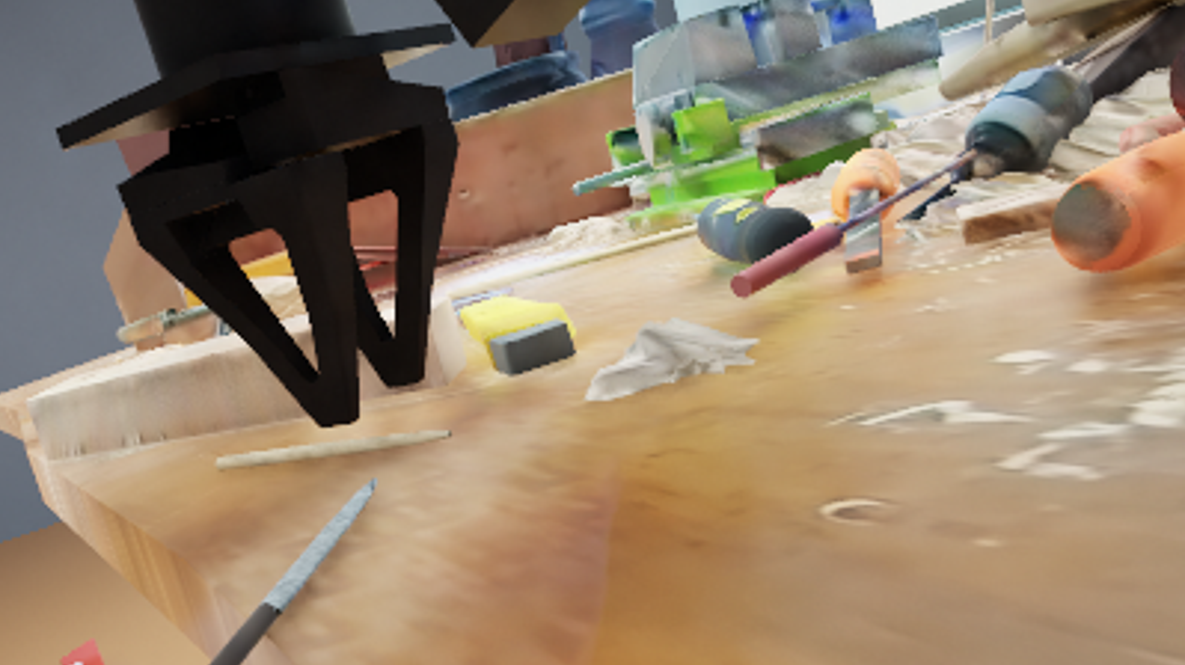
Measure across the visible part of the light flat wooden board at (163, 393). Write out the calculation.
True size ≈ 4.0 cm
Endpoints: (157, 353), (172, 439)
Size in the image = √((172 − 157)² + (439 − 353)²) = 87 px
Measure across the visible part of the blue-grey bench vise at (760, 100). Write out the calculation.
True size ≈ 24.7 cm
Endpoints: (609, 144), (940, 49)
Size in the image = √((940 − 609)² + (144 − 49)²) = 344 px
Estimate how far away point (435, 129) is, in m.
0.33
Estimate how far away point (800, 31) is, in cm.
71.9
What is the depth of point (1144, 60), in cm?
49.1
